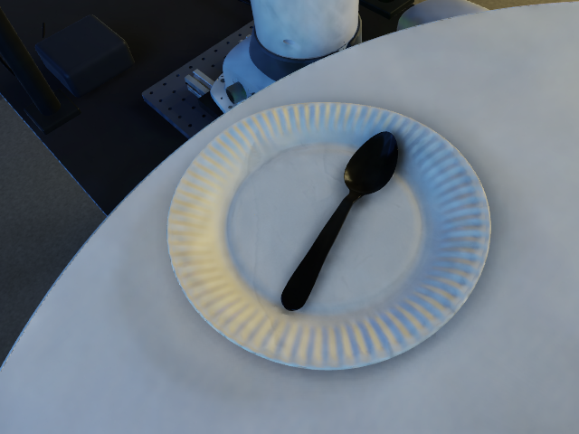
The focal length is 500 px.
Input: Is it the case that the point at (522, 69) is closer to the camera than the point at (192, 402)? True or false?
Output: False.
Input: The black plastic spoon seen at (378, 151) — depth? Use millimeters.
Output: 386 millimeters.
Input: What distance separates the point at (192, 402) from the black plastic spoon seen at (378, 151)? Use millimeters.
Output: 225 millimeters.
